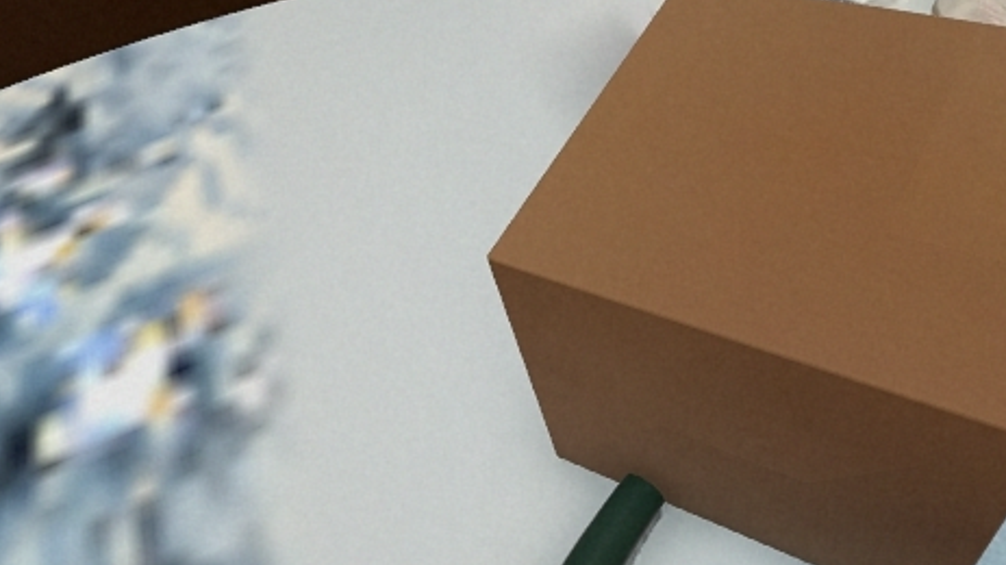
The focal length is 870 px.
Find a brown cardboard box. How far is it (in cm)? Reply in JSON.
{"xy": [941, 205], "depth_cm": 14.2}
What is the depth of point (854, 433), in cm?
13.9
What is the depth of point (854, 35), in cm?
16.8
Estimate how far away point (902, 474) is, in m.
0.142
